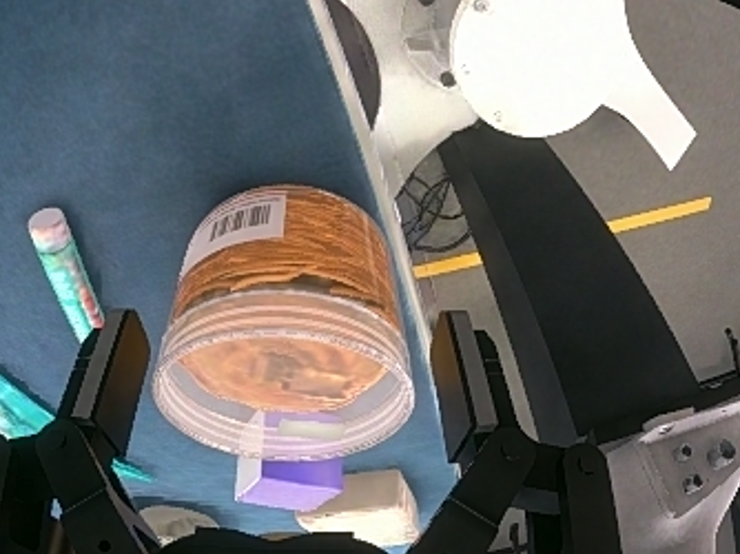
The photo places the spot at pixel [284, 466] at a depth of 0.237 m.
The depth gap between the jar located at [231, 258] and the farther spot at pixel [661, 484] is 0.179 m.
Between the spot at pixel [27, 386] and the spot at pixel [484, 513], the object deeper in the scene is the spot at pixel [27, 386].
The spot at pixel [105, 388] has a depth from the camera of 0.095 m.
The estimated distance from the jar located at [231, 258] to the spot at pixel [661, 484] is 0.383 m.
